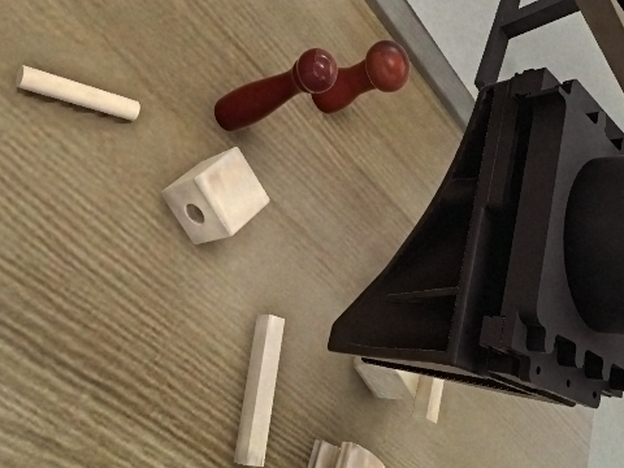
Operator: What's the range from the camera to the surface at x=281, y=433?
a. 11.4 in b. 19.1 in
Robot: a
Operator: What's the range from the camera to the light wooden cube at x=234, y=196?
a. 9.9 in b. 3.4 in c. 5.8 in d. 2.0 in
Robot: a
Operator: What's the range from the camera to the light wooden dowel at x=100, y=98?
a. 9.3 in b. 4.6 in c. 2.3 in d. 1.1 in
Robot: a
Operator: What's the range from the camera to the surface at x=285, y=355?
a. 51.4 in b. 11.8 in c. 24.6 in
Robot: b
